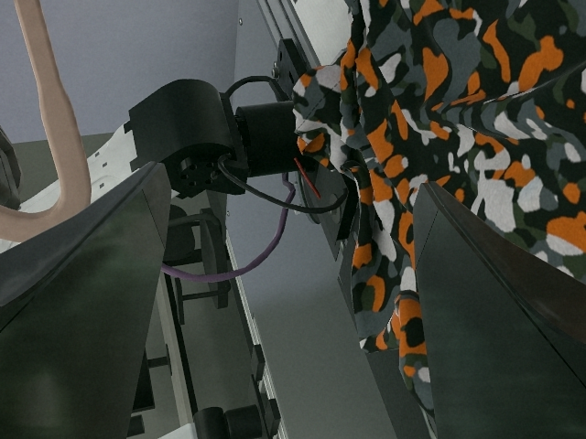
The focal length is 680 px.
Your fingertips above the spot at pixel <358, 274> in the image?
Yes.
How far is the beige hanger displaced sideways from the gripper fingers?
3.9in left.
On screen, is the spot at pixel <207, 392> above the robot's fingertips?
No.
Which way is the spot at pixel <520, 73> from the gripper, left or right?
Right.
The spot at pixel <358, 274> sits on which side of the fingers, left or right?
Right.
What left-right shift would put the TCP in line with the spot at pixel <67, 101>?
3.7in left.
